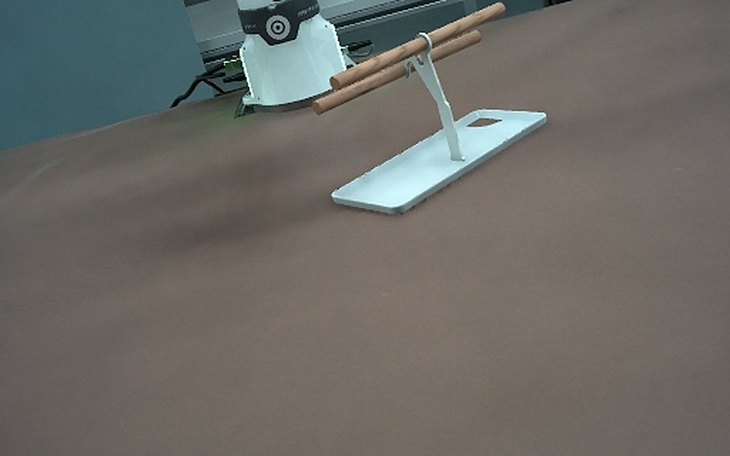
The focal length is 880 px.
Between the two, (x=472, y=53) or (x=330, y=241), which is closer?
(x=330, y=241)

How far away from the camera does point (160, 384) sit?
66.8 cm

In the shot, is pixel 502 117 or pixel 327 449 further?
pixel 502 117

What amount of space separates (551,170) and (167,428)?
439mm

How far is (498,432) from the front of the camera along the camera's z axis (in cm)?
50.8

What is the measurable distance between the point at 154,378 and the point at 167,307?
0.406 feet

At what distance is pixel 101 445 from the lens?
61.3 cm

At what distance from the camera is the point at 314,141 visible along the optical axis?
113.1 cm

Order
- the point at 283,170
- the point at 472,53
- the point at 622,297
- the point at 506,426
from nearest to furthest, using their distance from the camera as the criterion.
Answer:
the point at 506,426 < the point at 622,297 < the point at 283,170 < the point at 472,53

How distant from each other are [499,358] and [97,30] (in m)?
1.767

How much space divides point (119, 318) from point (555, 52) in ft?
2.348

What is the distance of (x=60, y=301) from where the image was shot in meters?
0.870

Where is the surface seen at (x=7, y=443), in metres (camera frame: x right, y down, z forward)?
(-0.265, 0.160, 0.649)

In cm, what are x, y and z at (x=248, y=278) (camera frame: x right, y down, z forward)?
(-10.6, 4.6, 80.1)

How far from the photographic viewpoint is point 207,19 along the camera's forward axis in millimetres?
2445

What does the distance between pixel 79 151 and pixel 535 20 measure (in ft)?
2.512

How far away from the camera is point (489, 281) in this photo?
67.9 centimetres

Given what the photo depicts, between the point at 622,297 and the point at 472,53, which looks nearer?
the point at 622,297

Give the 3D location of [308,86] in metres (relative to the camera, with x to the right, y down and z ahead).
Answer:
(-0.082, -0.208, 1.283)

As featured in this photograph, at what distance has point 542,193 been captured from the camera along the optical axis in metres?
0.801

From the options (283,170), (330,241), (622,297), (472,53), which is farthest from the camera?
(472,53)

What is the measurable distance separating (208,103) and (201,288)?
2.435ft

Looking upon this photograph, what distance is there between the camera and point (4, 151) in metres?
1.572
